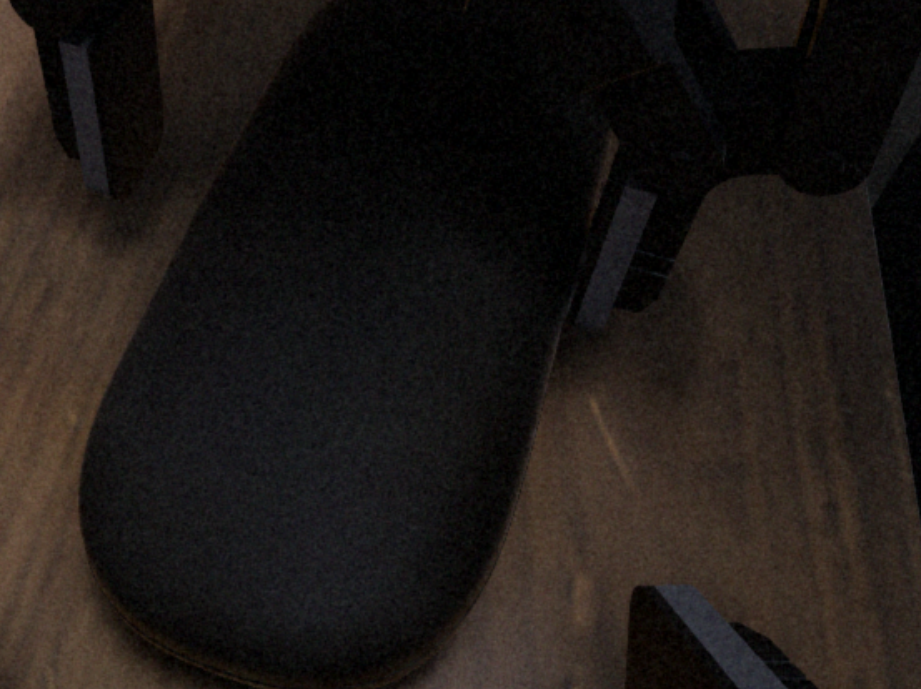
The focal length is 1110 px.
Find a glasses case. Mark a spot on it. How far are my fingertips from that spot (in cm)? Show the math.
Where the fingertips would meet: at (304, 638), depth: about 15.1 cm
Glasses case: at (393, 207), depth: about 19.2 cm
Ahead = object depth - fingertip depth = 19.2 - 15.1 = 4.1 cm
Right of the fingertips: about 1.5 cm
Down from the fingertips: about -6.5 cm
Total distance = sqrt(ahead^2 + right^2 + down^2) = sqrt(4.1^2 + 1.5^2 + (-6.5)^2) = 7.8 cm
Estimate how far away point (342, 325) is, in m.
0.178
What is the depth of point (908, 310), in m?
0.729
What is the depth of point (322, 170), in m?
0.196
